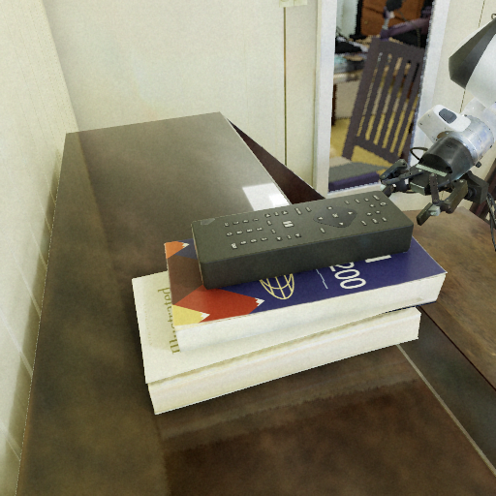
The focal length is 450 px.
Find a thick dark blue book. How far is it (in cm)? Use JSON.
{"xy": [407, 280], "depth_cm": 31.3}
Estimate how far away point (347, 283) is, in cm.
31.6
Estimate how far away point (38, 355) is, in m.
0.349
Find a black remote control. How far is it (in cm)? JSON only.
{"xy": [267, 230], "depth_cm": 33.0}
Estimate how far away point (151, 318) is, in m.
0.344
